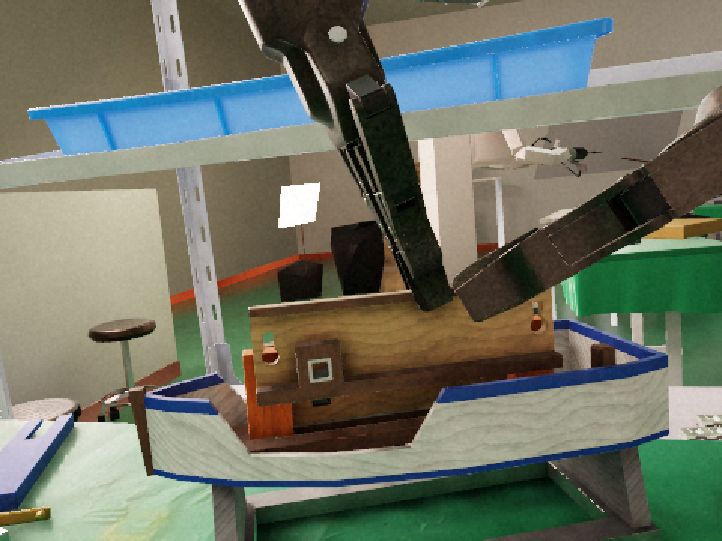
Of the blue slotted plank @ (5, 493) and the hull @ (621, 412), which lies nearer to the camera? the hull
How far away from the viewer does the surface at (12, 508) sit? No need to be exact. ~46 cm
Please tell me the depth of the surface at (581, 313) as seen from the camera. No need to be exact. ~201 cm
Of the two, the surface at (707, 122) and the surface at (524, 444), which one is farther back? the surface at (524, 444)
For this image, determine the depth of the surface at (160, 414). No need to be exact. ~34 cm
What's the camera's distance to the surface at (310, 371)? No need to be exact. ~32 cm
